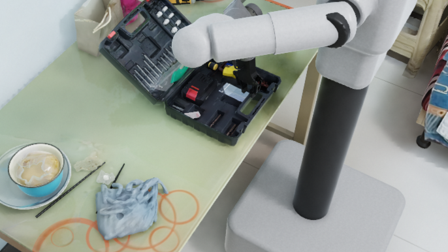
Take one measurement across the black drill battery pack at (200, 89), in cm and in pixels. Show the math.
Actual size ≈ 7.3 cm
Opposite edges: (190, 81), (208, 96)
Size in pixels = sqrt((208 - 190)^2 + (96 - 81)^2) = 23 px
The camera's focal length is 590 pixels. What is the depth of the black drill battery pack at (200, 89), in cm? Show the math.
Distance from the camera = focal length * actual size / size in pixels = 590 * 7.3 / 23 = 187.3 cm
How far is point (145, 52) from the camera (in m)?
1.77
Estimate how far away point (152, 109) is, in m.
1.75
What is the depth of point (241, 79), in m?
1.66
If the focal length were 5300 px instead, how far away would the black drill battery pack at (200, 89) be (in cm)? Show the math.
Distance from the camera = focal length * actual size / size in pixels = 5300 * 7.3 / 23 = 1682.2 cm
